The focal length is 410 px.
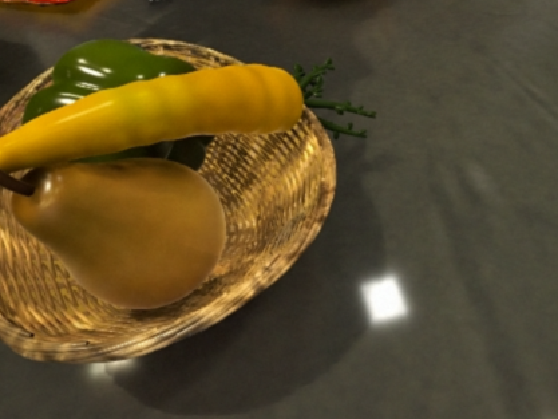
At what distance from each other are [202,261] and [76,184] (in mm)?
63

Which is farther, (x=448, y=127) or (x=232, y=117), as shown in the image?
(x=448, y=127)

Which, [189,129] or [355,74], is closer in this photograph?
[189,129]

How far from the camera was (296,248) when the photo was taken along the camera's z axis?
0.518 feet

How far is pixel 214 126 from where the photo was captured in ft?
0.582

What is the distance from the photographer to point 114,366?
208 millimetres

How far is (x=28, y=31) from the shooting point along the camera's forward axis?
430 mm

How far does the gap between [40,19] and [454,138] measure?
0.457 metres

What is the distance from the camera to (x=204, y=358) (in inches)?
8.12

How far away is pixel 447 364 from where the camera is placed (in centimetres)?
19.5

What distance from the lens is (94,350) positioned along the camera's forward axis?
144 millimetres

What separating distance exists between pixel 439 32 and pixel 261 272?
35.8cm

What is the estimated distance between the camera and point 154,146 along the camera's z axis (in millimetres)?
200

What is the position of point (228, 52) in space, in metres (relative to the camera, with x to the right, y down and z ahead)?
(-0.049, -0.154, 0.382)

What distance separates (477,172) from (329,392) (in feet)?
0.557

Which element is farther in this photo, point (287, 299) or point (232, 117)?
point (287, 299)

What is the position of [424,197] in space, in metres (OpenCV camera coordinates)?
(0.094, -0.009, 0.256)
